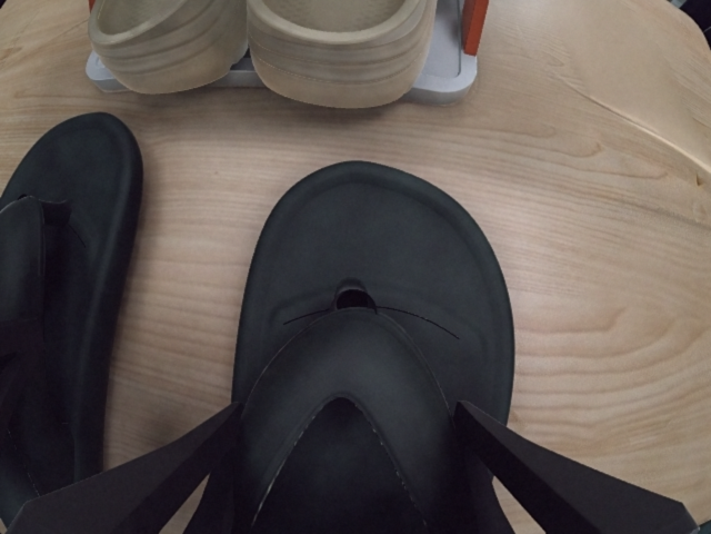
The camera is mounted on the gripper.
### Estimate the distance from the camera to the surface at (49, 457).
9.9 cm

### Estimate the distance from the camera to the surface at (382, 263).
14.1 cm

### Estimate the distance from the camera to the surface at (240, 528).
8.5 cm

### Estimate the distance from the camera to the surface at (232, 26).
13.9 cm

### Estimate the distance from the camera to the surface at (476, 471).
8.8 cm

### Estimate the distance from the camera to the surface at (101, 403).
13.5 cm

